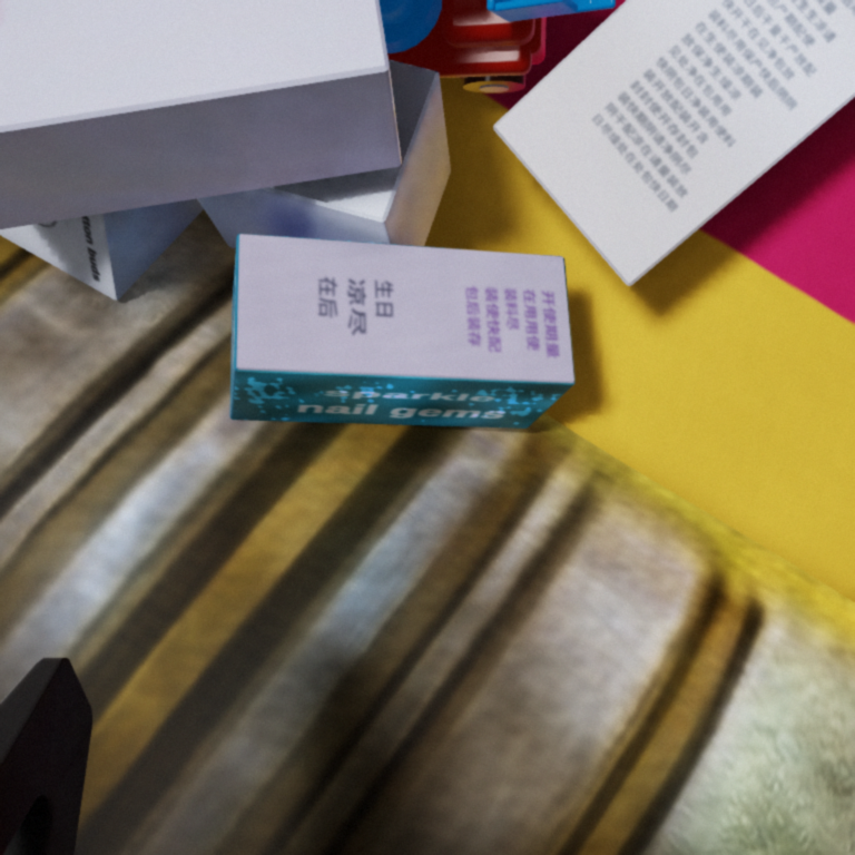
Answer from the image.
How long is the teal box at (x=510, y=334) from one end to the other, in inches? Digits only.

2.6

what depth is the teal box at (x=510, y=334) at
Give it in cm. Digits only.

19.0

